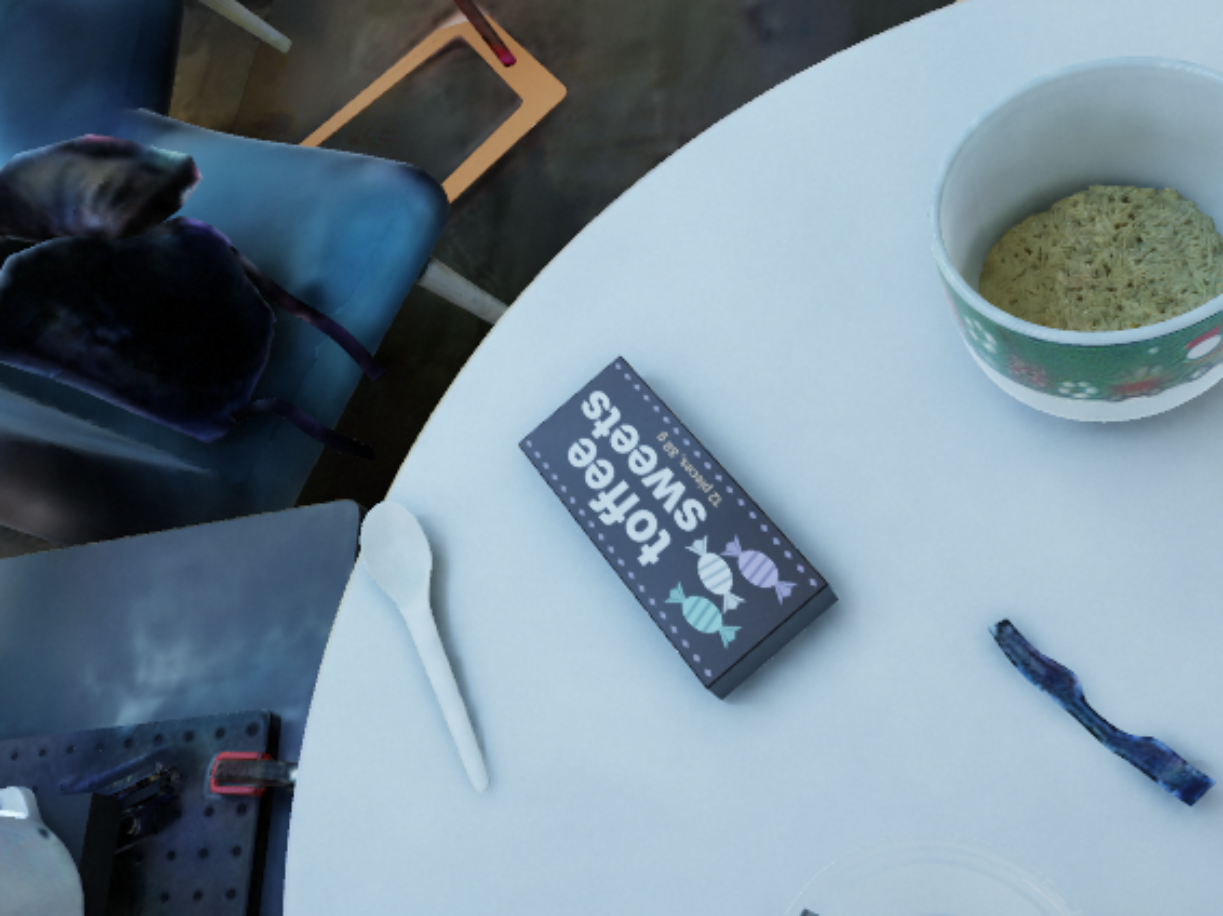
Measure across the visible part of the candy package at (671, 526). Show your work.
Physical span ≈ 6.4 cm
Endpoints: (617, 574), (731, 475)
Apparent span = √((731 − 617)² + (574 − 475)²) = 151 px
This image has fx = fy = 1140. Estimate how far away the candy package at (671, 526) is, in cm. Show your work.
Depth = focal length × physical span / apparent span = 1140 × 6.4 / 151 = 48.3 cm
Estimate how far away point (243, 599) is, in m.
0.806
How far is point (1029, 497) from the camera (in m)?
0.455
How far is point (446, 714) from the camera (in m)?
0.508
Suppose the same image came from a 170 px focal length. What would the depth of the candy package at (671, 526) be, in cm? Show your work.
Depth = focal length × physical span / apparent span = 170 × 6.4 / 151 = 7.2 cm
